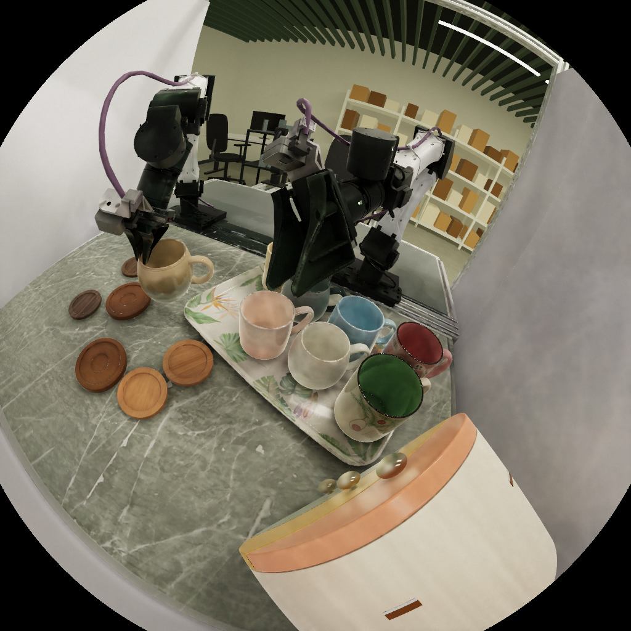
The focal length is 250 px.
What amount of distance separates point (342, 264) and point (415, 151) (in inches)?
12.10

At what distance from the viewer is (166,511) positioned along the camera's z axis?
20.7 cm

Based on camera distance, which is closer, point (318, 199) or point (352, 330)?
point (318, 199)

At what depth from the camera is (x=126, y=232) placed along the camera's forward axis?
0.27m

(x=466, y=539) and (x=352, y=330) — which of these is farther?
(x=352, y=330)

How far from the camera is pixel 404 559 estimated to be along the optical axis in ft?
0.23

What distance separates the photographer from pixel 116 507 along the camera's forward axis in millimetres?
179

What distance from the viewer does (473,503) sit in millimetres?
87

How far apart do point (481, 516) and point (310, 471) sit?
0.27 meters

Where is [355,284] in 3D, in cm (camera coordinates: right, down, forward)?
(10.2, -7.8, 62.2)

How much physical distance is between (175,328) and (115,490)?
310 mm

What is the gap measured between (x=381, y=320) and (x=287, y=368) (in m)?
0.19

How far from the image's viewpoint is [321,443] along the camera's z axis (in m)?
0.32

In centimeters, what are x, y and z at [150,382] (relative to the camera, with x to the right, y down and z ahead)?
(-26.5, 10.7, 32.3)

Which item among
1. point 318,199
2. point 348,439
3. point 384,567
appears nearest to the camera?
point 384,567

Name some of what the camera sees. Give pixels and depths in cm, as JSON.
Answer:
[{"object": "floral cup", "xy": [384, 376], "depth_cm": 37.5}, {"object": "pink cup", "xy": [268, 309], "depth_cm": 43.5}, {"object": "light brown coaster", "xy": [152, 396], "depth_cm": 30.9}, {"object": "tan cup", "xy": [170, 271], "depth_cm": 33.0}, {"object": "light grey cup", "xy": [320, 363], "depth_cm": 33.6}]

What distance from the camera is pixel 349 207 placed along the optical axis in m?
0.27

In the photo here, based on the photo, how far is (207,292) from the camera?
479 mm
